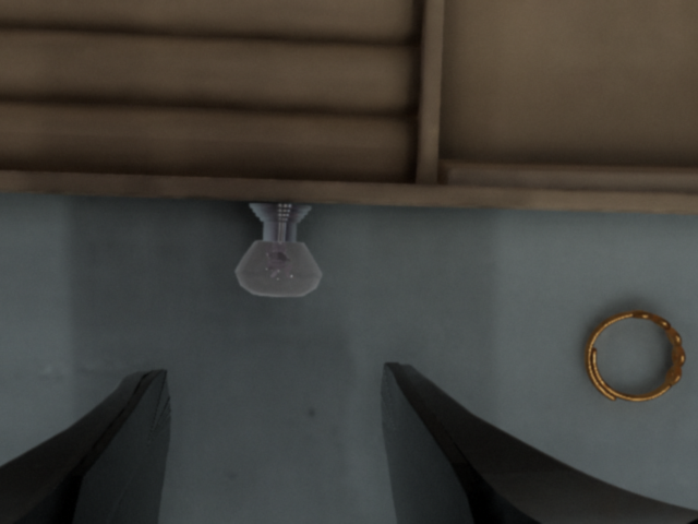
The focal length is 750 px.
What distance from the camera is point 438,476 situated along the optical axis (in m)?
0.096

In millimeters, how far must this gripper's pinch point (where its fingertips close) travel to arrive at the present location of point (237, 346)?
36

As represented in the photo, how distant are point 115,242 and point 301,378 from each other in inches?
2.09

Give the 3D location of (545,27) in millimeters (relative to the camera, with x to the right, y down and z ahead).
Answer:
(44, -53, 171)

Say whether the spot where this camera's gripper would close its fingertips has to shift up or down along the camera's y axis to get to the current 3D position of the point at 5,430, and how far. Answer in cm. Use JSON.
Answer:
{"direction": "down", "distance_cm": 2.2}

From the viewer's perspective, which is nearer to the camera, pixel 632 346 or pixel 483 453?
pixel 483 453

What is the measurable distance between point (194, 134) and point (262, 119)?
0.047 ft

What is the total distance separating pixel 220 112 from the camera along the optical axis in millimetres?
157

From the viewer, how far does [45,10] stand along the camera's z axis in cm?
15.3

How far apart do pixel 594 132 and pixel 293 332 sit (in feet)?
0.270

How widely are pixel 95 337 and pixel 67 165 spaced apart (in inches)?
1.61

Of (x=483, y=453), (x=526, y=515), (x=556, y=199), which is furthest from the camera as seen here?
(x=556, y=199)

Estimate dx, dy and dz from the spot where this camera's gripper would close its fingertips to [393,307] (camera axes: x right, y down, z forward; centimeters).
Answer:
(2.5, -0.7, 3.5)

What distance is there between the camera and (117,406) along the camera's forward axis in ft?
0.376

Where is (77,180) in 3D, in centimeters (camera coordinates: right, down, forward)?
(-5.2, -1.5, 14.2)

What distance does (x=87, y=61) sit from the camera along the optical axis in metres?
0.153

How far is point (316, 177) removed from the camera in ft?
0.522

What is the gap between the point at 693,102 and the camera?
0.568 ft

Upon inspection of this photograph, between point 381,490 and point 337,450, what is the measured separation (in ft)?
0.046

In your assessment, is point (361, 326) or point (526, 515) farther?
point (361, 326)

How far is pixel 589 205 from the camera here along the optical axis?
147mm

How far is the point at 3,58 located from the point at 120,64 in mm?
24

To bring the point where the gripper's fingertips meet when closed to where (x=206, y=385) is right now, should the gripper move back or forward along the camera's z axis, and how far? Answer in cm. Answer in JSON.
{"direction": "forward", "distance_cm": 3.4}

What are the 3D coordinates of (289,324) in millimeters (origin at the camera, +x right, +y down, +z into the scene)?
(-14, 15, 174)

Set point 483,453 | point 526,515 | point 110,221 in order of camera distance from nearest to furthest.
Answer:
1. point 526,515
2. point 483,453
3. point 110,221

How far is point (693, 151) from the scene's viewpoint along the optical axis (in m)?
0.174
